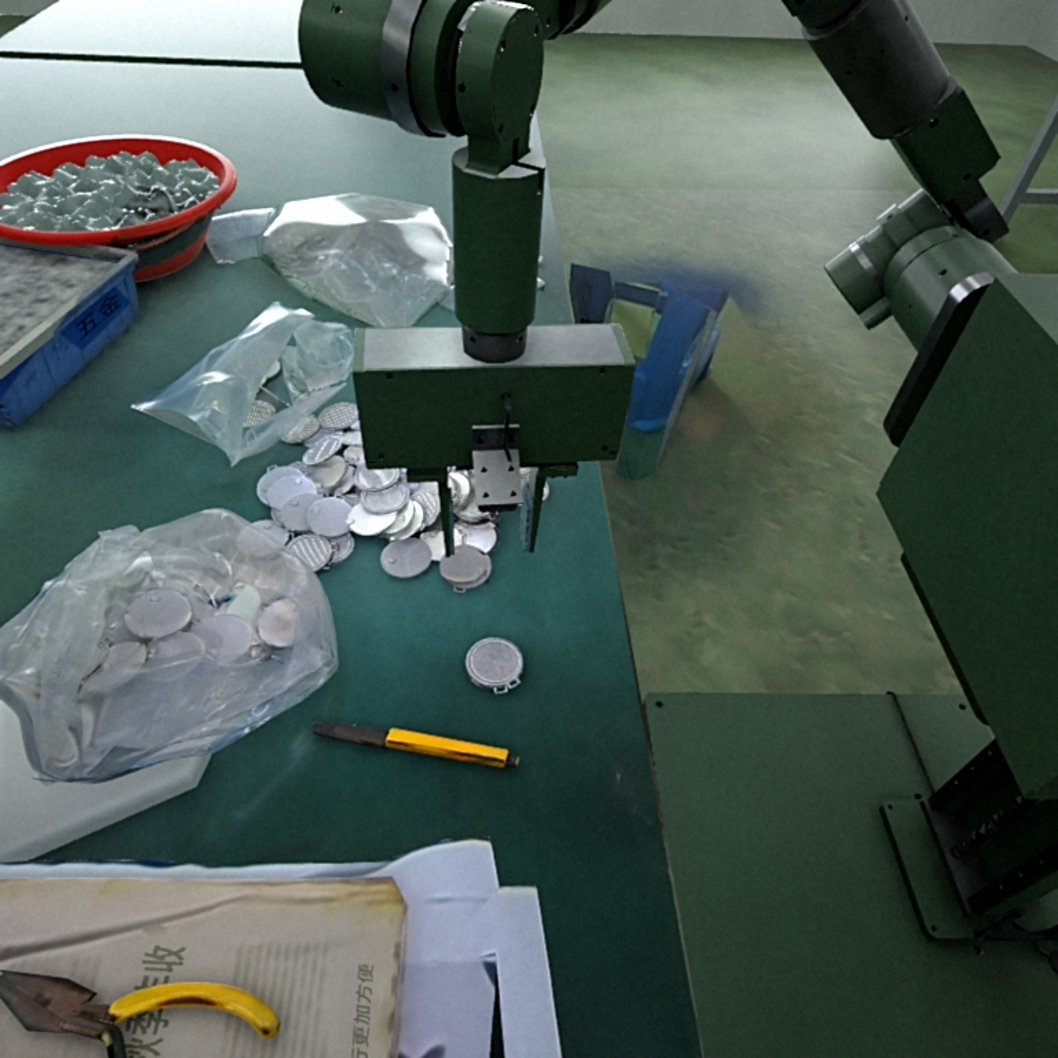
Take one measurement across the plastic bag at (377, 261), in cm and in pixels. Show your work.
Physical span ~ 25.6 cm
Opposite edges: (256, 242), (450, 274)
Span in the image = sqrt((450 - 256)**2 + (274 - 242)**2) = 197 px
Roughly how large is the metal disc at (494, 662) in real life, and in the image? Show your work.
Physical span ~ 4.2 cm
Opposite edges: (465, 660), (523, 664)
Span in the image = sqrt((523 - 465)**2 + (664 - 660)**2) = 58 px
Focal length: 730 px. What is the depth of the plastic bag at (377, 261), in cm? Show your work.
Distance from the camera = focal length * physical span / span in the image = 730 * 25.6 / 197 = 94.9 cm
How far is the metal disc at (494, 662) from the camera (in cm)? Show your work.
Distance from the camera = focal length * physical span / span in the image = 730 * 4.2 / 58 = 52.9 cm
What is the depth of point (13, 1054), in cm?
29.3
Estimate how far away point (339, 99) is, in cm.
32.8
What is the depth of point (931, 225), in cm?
66.9
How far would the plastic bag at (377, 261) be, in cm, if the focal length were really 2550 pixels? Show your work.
Distance from the camera = focal length * physical span / span in the image = 2550 * 25.6 / 197 = 331.4 cm
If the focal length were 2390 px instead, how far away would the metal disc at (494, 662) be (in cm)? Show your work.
Distance from the camera = focal length * physical span / span in the image = 2390 * 4.2 / 58 = 173.1 cm
